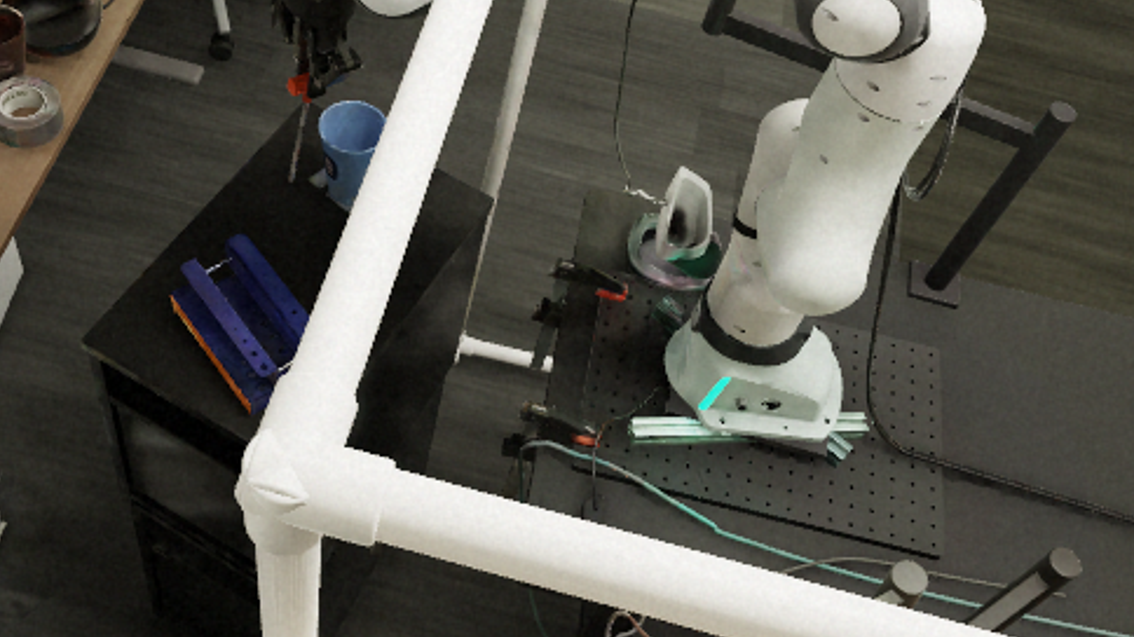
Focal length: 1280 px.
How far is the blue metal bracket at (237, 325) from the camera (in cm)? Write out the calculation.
Actual span ≈ 13.0 cm
Endpoints: (204, 350), (288, 288)
Span in pixels = √((288 - 204)² + (350 - 288)²) = 104 px
Depth = focal length × actual span / span in pixels = 1280 × 13.0 / 104 = 160.0 cm
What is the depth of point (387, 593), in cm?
245.1
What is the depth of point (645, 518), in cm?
152.2
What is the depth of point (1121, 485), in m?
1.62
